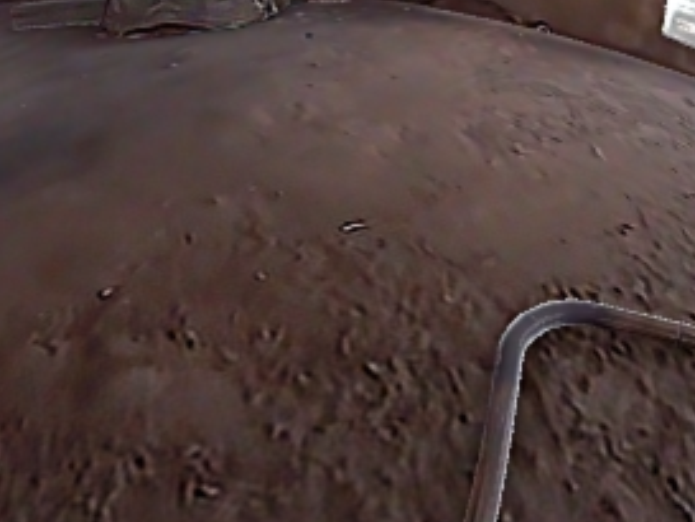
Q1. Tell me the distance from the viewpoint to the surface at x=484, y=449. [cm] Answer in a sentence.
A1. Seen from the camera, the surface at x=484, y=449 lies at a depth of 38.5 centimeters.

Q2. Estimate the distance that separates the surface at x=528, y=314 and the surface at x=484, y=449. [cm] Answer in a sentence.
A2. The real-world distance between the surface at x=528, y=314 and the surface at x=484, y=449 is approximately 13.9 centimeters.

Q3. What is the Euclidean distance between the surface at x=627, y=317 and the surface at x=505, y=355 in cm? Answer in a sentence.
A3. The segment joining the surface at x=627, y=317 and the surface at x=505, y=355 has a length of 13.3 centimeters.

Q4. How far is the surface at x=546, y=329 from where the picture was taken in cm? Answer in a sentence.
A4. The surface at x=546, y=329 lies at roughly 48.6 centimeters from the camera.

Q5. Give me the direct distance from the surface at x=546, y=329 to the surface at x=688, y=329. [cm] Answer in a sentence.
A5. The direct distance between the surface at x=546, y=329 and the surface at x=688, y=329 works out to 14.0 centimeters.

